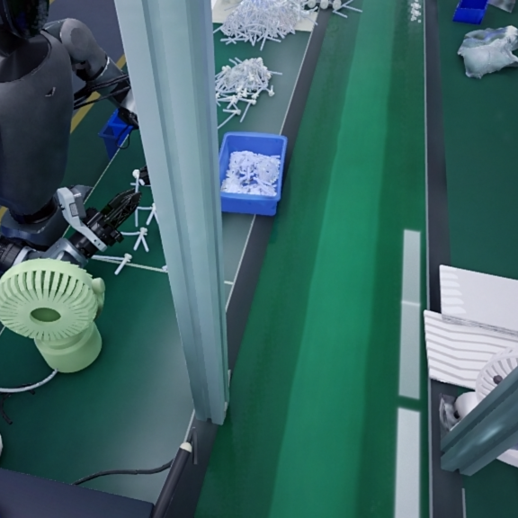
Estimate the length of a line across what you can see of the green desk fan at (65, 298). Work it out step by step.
True span ≈ 12.7 cm
Opposite edges: (30, 338), (88, 274)
Apparent span = sqrt((88 - 30)^2 + (338 - 274)^2) = 86 px
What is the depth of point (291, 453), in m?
0.661
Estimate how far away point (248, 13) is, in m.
1.437
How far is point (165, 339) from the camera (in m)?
0.772
